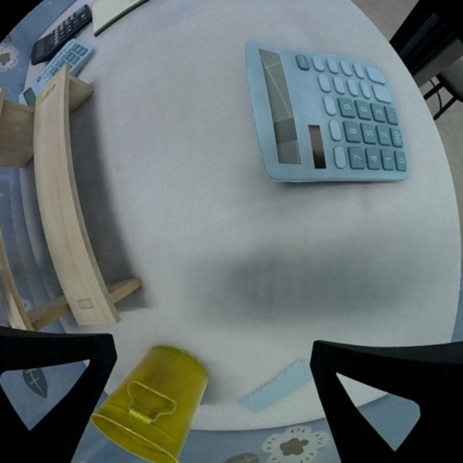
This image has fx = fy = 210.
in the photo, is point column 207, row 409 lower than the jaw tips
Yes.
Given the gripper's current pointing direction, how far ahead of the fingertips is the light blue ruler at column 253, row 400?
That'd be 12.8 centimeters.
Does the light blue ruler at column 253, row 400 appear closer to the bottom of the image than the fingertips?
Yes.
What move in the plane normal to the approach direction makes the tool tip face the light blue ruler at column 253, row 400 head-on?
Correction is 3.8 centimeters to the right and 16.5 centimeters down.
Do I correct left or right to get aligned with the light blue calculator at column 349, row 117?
Hmm, right.
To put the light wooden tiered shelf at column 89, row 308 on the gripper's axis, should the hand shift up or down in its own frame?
To aim directly at the light wooden tiered shelf at column 89, row 308, the end effector must shift, in its own frame, down.
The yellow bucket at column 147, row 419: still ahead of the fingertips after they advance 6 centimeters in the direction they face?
no
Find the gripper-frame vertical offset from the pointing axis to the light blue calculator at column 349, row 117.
In gripper coordinates, the vertical correction needed to align with the light blue calculator at column 349, row 117 is 14.5 centimeters up.
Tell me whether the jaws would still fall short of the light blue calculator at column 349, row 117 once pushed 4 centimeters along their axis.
yes
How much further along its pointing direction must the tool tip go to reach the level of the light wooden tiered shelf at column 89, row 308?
8.1 centimeters along the approach axis.
